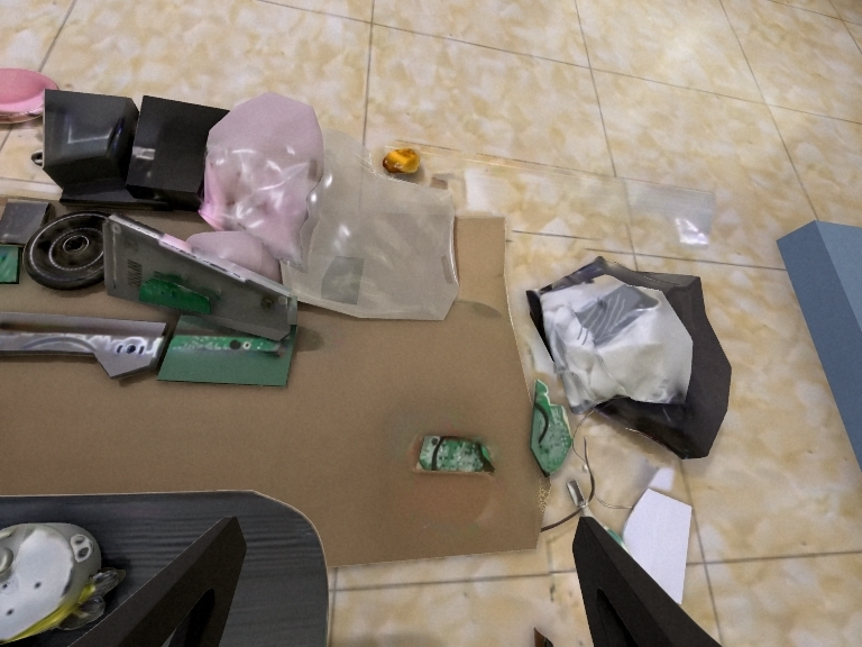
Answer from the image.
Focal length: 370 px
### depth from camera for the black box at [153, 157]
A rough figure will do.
51 centimeters

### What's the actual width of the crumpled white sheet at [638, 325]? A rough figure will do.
20 centimeters

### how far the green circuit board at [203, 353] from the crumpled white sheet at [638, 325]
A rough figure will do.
58 centimeters

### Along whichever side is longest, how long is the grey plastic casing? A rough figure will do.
23 centimeters

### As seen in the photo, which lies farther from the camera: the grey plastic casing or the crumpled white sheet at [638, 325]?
the crumpled white sheet

